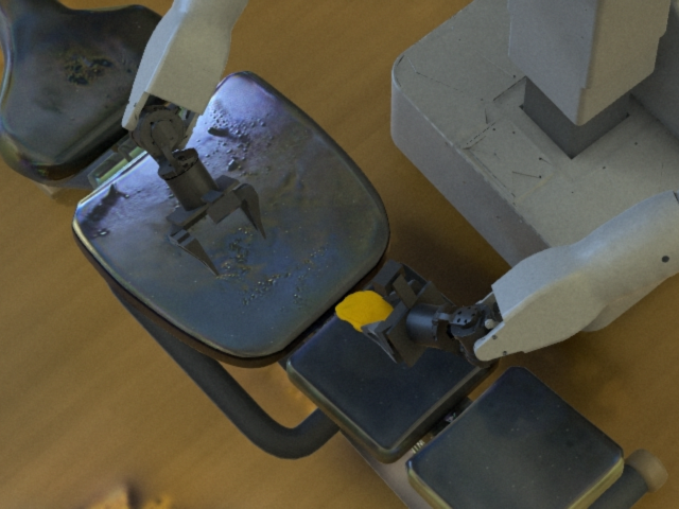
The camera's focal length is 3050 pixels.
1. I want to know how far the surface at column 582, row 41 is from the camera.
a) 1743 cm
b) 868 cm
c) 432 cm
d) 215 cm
c)
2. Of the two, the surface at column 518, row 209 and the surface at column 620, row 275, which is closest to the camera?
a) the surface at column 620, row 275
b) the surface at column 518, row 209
a)
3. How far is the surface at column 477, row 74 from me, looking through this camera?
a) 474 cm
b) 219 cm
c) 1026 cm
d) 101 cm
a)
